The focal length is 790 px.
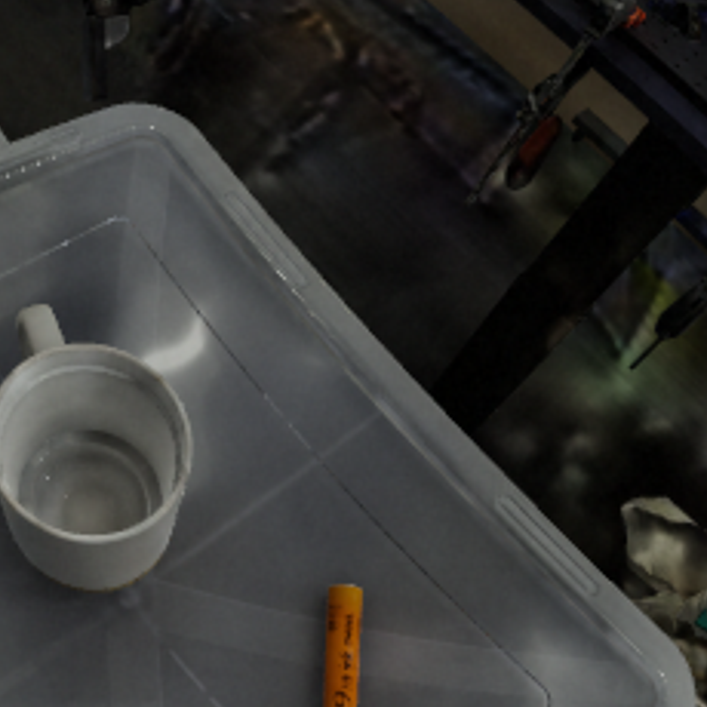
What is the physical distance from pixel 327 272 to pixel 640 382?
632mm

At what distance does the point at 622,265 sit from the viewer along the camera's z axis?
0.75m

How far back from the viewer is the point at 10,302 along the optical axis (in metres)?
0.46

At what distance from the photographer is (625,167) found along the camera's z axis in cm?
69.3

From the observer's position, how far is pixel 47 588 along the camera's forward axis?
387mm

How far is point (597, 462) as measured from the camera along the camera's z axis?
1316 millimetres

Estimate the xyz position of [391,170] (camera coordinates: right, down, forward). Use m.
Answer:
(0.072, -0.357, 1.526)

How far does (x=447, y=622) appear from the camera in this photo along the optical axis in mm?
442

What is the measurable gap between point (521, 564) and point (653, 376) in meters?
1.11

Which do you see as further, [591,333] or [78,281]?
[591,333]

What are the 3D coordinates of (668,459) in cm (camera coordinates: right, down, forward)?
(56.9, 20.6, 136.8)

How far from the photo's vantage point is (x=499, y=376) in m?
0.95

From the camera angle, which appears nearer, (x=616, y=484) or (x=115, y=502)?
(x=115, y=502)

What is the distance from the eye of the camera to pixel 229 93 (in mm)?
1486

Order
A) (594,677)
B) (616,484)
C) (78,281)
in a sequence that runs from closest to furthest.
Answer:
1. (594,677)
2. (78,281)
3. (616,484)

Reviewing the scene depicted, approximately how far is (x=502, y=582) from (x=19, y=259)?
0.36 metres

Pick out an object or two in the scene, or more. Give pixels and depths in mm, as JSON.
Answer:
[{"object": "white mug", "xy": [75, 481], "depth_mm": 401}]

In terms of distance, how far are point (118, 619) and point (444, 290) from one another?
42.82 inches
